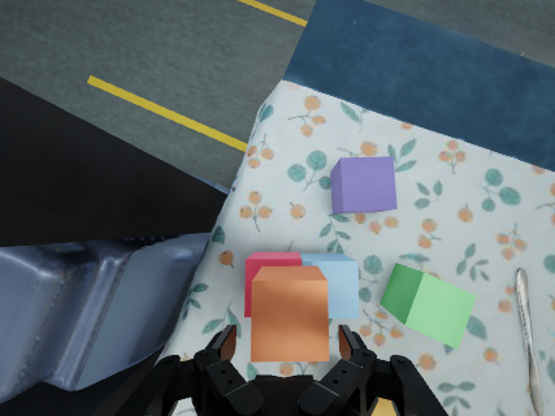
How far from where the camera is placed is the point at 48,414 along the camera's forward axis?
40.7 cm

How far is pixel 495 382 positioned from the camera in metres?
0.283

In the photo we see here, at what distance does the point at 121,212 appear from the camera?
32.5 cm

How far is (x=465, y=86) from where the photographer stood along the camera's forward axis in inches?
12.98

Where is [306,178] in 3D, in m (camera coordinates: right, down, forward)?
(0.050, -0.048, 0.333)

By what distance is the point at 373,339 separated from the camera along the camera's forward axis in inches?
11.90

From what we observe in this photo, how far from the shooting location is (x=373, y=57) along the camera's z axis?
346 mm

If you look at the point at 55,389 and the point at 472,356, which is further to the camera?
the point at 55,389

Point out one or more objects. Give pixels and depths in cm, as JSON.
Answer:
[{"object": "green cube", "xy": [443, 300], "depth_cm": 23.5}, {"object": "orange cube", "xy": [295, 304], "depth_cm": 18.3}, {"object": "purple cube", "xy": [376, 191], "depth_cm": 25.5}, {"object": "silver table knife", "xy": [537, 401], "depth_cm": 27.4}]

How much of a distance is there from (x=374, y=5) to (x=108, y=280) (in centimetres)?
68.9

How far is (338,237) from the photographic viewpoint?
32.1cm

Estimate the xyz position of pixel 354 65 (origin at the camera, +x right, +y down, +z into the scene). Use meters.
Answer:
(0.138, -0.251, 0.347)

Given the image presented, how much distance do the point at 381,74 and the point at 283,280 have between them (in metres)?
0.383

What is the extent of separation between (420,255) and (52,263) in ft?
1.840

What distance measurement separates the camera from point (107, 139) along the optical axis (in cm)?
26.6

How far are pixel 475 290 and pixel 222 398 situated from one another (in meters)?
0.402

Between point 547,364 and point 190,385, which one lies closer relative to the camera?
point 190,385

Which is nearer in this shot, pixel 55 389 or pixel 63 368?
pixel 63 368
